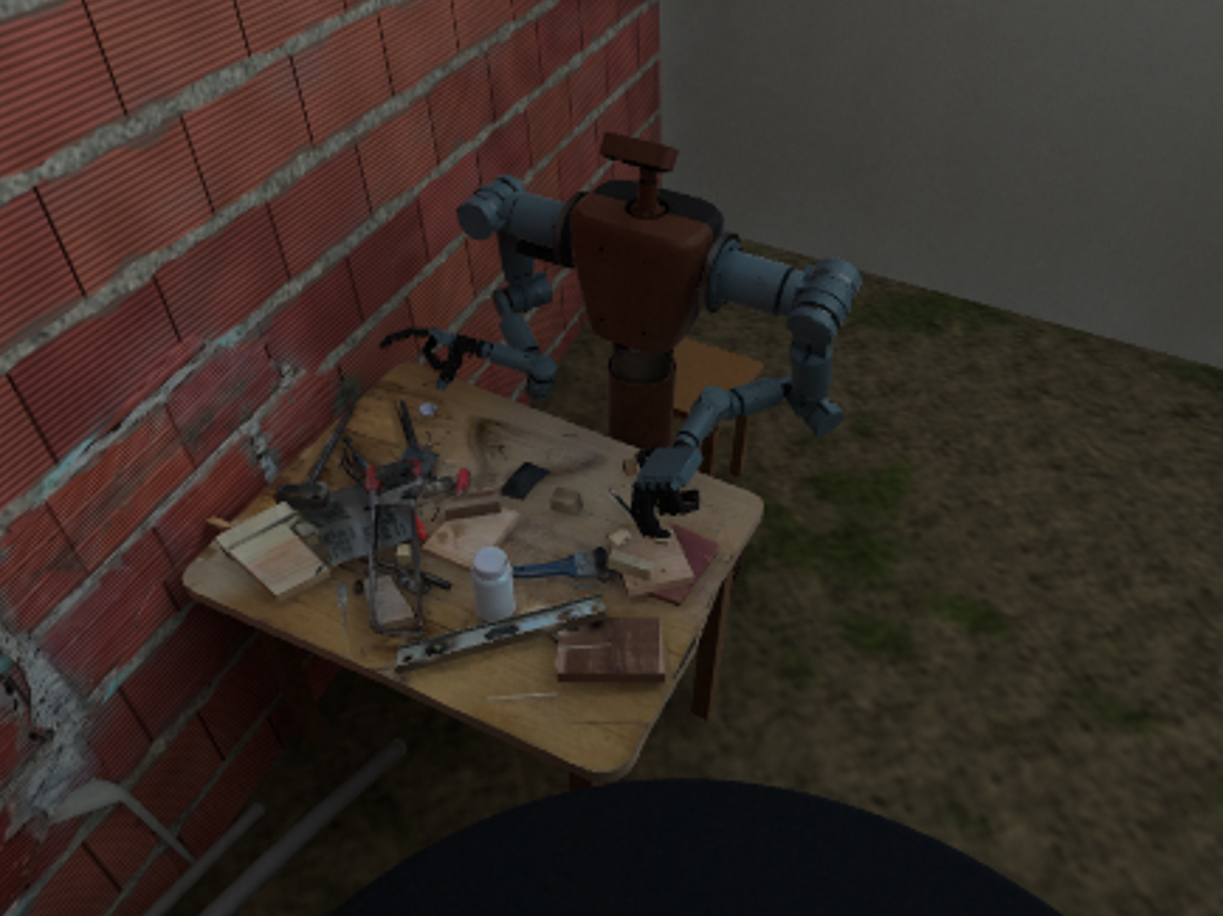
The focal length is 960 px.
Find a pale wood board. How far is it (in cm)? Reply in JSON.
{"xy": [297, 573], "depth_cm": 188.2}
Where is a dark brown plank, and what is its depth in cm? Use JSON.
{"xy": [596, 641], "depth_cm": 173.7}
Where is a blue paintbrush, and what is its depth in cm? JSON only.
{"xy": [576, 567], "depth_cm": 190.0}
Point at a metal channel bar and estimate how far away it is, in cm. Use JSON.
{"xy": [477, 638], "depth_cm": 175.8}
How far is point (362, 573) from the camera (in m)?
1.91
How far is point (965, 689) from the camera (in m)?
2.54
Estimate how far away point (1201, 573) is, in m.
2.81
